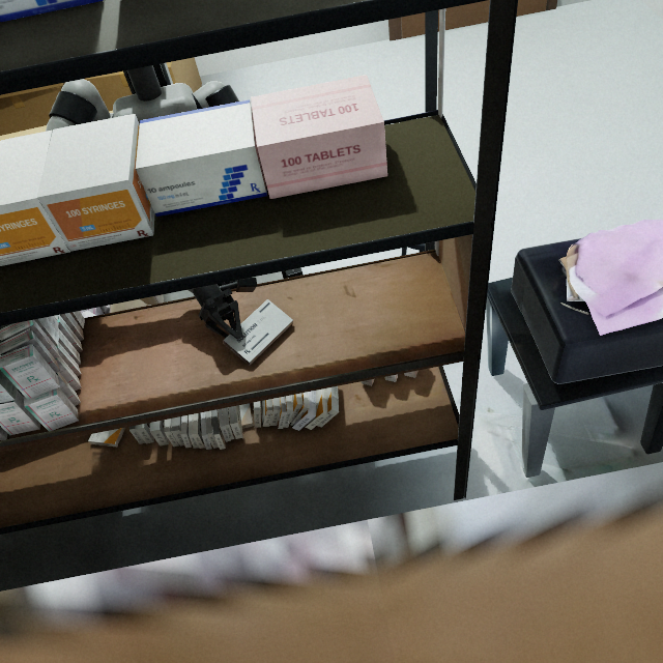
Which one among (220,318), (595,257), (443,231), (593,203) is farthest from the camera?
(593,203)

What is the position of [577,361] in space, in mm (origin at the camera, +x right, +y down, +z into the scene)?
(575, 69, 1477)

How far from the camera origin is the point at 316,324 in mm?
1438

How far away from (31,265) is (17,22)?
41.7 centimetres

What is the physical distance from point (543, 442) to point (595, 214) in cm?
122.8

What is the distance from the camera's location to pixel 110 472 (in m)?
1.68

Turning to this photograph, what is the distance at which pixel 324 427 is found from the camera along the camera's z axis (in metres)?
1.69

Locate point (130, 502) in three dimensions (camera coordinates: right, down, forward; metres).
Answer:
(-0.512, 0.436, 1.607)

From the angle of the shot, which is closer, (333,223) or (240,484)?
(333,223)

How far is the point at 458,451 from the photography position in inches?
64.90

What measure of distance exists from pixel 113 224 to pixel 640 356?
1.21m

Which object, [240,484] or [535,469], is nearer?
[240,484]

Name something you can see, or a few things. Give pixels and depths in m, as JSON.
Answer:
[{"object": "purple cloth", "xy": [638, 272], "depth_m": 1.461}, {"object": "pink box", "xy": [339, 117], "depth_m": 1.081}]

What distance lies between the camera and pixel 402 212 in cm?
107.8

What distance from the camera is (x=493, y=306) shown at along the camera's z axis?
180.5 centimetres

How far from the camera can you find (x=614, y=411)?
2007mm

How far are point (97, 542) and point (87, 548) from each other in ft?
0.11

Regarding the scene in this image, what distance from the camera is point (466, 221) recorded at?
104.6 cm
